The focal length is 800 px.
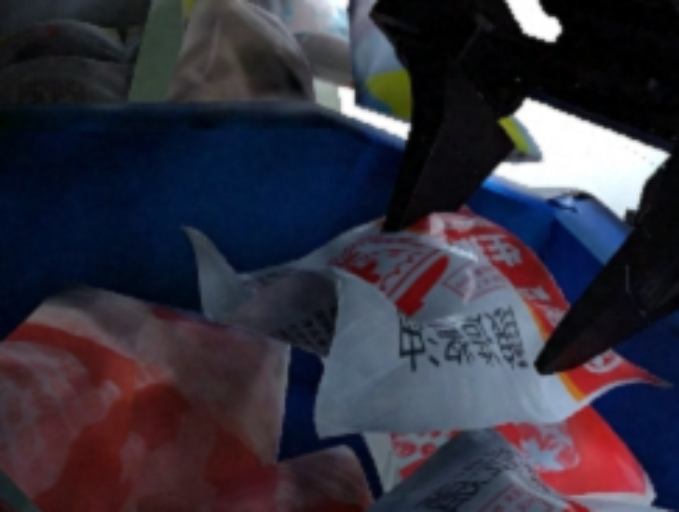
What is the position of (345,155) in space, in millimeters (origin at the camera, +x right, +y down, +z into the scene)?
(2, -38, 322)

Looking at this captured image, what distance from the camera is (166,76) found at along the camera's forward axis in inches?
17.71

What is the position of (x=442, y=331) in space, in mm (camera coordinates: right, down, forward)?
(28, 21, 215)

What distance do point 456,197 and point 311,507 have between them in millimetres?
126

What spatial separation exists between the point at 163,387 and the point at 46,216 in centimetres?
8.4

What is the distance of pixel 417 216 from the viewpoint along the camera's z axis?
0.948 feet

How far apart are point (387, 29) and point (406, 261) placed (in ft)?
0.326

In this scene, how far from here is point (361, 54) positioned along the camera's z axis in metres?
0.351

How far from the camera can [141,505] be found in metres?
0.223

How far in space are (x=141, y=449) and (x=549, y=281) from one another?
0.153 m

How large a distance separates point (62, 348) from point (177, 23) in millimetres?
270

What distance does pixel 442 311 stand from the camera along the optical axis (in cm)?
23.5

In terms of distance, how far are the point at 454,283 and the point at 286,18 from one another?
25.1 cm

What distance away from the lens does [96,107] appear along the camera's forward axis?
315 mm

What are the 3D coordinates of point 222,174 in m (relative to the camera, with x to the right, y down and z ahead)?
(-0.045, -0.030, 0.314)

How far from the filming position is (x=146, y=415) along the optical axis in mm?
260

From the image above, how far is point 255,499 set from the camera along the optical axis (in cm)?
23.7

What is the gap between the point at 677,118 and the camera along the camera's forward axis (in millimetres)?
247
